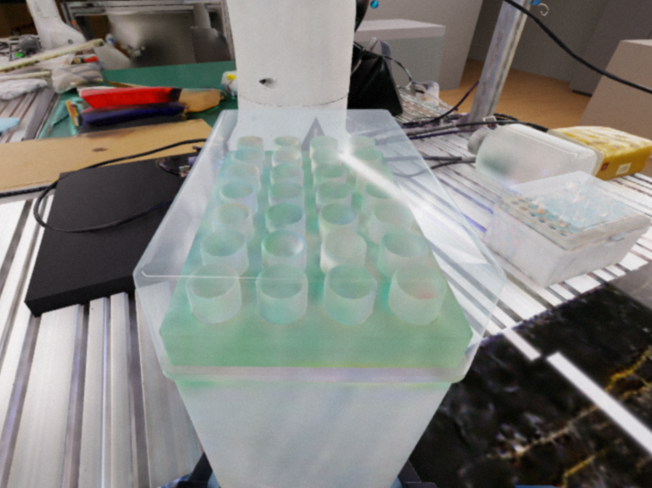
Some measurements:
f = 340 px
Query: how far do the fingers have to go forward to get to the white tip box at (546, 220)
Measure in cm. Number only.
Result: 12.4
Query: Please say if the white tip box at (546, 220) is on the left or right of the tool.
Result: right
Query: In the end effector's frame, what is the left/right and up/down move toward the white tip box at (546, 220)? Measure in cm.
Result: right by 23.0; up by 15.2
